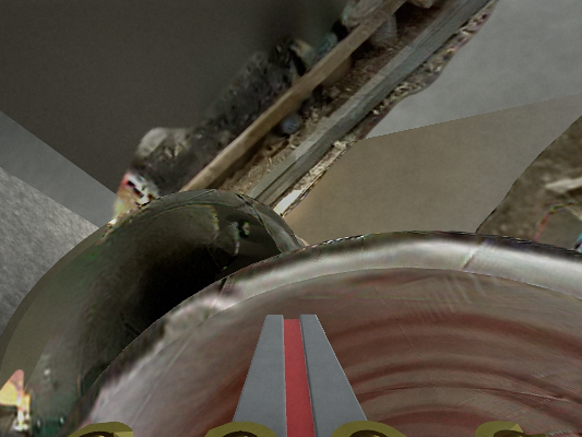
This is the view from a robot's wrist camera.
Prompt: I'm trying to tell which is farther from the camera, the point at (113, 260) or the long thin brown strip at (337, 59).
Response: The long thin brown strip at (337, 59), I'd say.

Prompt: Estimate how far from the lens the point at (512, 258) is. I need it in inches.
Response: Looks like 4.8 inches.

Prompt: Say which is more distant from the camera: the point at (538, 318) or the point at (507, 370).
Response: That's the point at (507, 370).

